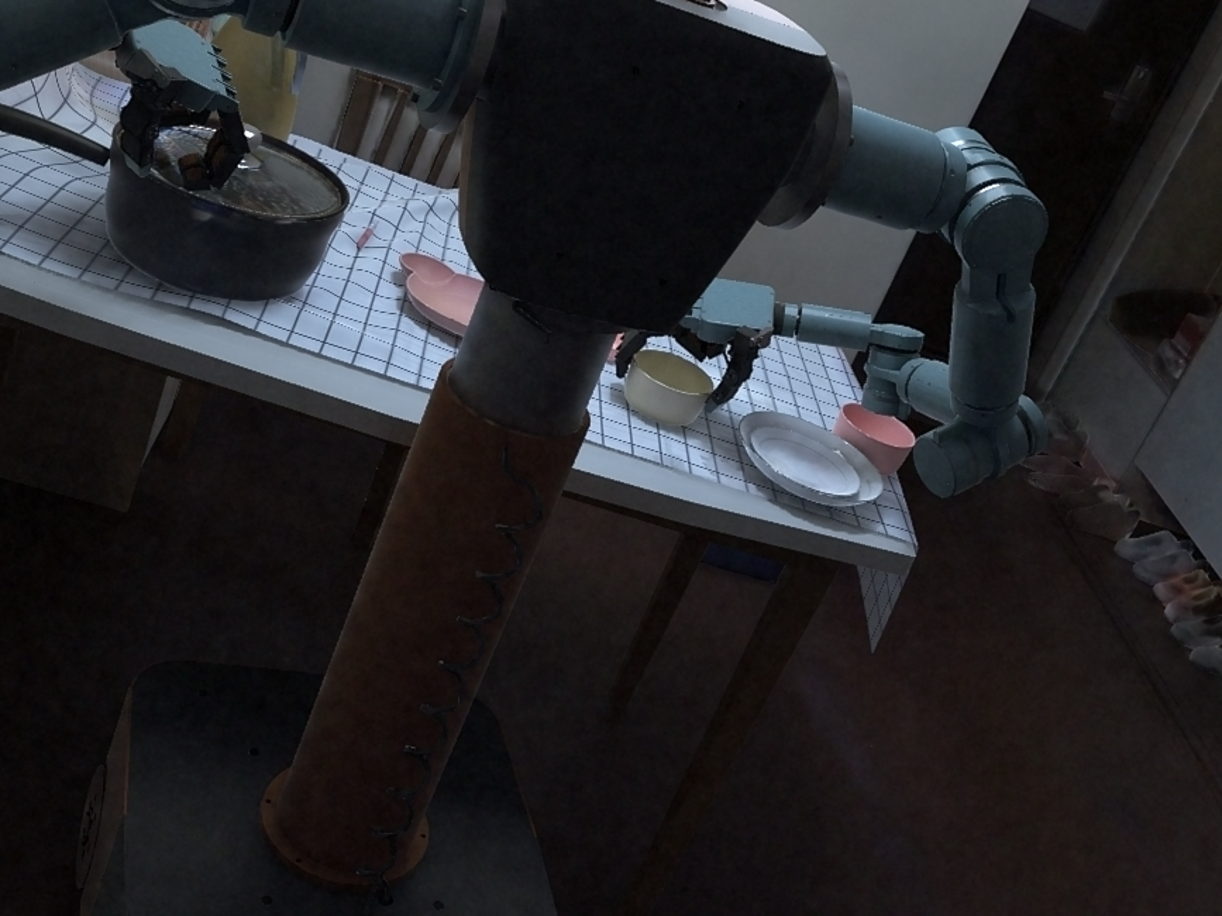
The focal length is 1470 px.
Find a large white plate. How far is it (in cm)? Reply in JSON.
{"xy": [746, 424], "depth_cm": 186.9}
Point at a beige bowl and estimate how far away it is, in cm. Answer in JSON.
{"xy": [665, 393], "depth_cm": 180.8}
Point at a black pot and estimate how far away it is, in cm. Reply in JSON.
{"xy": [185, 238], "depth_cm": 159.1}
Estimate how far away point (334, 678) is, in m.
1.537
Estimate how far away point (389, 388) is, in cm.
164.7
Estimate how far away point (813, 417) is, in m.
2.059
